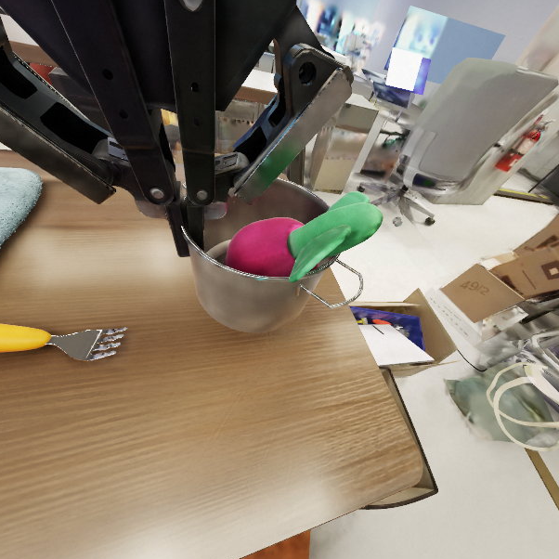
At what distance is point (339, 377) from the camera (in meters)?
0.201

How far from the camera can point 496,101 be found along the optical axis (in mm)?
1160

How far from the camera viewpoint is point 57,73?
1.002m

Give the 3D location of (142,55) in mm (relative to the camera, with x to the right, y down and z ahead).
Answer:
(-39, -64, 61)

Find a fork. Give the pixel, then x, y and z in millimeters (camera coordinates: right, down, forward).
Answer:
[84, 344], at (-152, 50, 171)

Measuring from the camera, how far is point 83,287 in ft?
0.662

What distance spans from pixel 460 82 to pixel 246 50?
1.830m

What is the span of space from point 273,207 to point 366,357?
16.5cm

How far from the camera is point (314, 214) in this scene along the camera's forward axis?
160mm

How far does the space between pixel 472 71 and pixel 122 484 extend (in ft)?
6.405

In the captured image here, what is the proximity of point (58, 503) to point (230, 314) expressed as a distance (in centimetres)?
13.9

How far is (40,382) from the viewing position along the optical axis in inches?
6.08

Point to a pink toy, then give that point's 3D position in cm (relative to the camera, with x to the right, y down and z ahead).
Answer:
(361, 220), at (3.5, -2.6, 9.5)

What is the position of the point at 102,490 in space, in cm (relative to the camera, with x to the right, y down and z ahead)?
(-10.3, 12.2, 13.1)

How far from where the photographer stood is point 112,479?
0.135 m

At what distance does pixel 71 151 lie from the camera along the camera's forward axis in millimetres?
72

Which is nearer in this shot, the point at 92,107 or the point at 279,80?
the point at 279,80

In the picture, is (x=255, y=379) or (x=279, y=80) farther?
(x=255, y=379)

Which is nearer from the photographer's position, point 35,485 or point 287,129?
point 287,129
